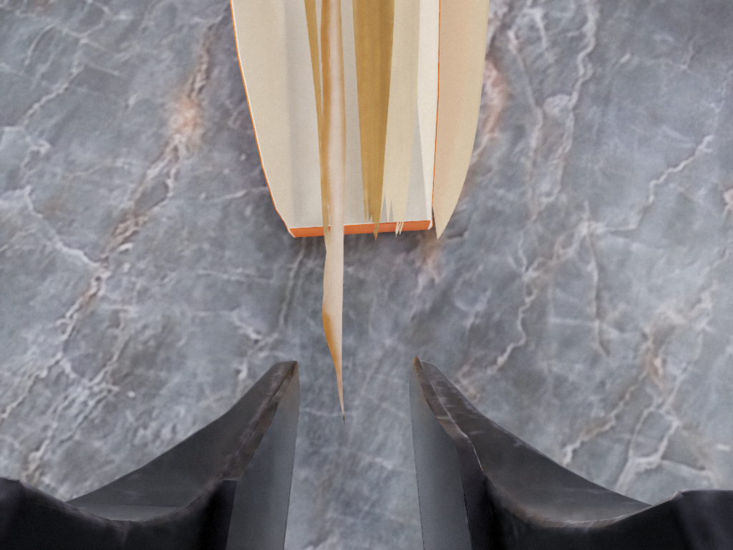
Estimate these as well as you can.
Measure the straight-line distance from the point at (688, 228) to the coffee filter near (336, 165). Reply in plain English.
Measured point to point, the point at (688, 228) and the coffee filter near (336, 165) are 149 millimetres apart.

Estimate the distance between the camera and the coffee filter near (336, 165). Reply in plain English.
Measured from the camera, the coffee filter near (336, 165) is 139 millimetres away.

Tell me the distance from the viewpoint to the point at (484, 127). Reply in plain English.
The distance from the camera to the point at (484, 127) is 232 millimetres.

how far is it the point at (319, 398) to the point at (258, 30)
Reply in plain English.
The distance of the point at (319, 398) from the point at (258, 30) is about 117 millimetres.

